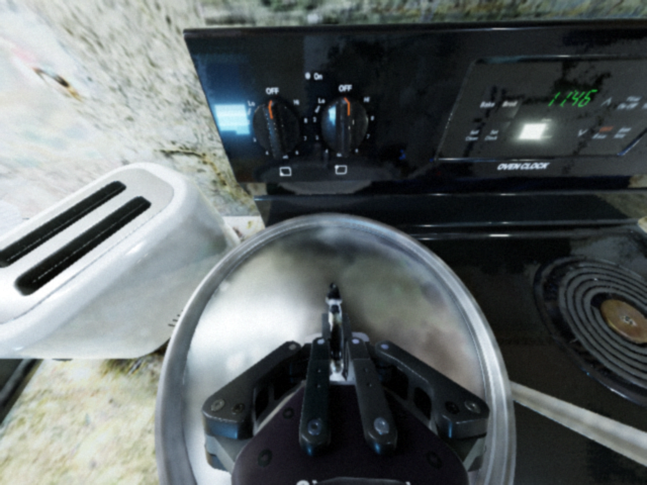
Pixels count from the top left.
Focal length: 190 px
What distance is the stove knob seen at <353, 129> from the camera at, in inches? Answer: I'd say 8.1 in.
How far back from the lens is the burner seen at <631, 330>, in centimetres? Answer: I'd say 29.4 cm.
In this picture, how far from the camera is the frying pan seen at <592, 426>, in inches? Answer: Maybe 7.2 in.
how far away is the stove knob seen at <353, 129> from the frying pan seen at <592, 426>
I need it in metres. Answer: Roughly 0.370 m in a straight line.
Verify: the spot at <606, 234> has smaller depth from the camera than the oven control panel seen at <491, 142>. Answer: no
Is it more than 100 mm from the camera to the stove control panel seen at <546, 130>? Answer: yes
